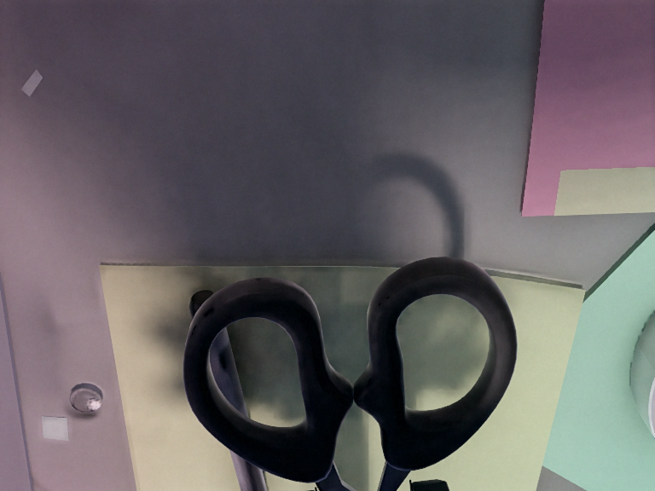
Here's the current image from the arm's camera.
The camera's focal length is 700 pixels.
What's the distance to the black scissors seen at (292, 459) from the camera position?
15.4 cm

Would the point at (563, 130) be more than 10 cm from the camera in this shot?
yes

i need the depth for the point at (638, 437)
21.2 cm

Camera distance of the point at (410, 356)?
19.0 cm

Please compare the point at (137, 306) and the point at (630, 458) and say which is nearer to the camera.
the point at (137, 306)

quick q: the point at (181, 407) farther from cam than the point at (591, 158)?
yes

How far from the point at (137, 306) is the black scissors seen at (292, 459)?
5.7 cm

